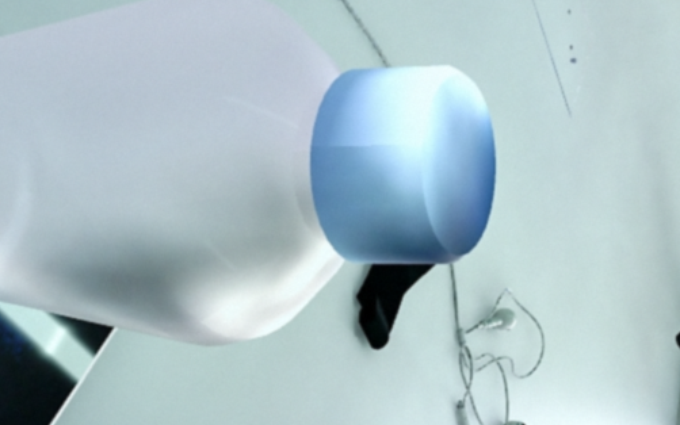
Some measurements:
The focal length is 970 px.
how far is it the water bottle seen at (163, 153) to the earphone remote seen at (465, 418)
43.9cm
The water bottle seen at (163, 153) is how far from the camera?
14.9cm
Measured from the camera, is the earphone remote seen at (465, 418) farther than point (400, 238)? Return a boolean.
True
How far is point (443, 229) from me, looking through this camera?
14.9cm
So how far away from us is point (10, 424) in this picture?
26.0cm
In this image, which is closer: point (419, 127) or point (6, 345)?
Point (419, 127)
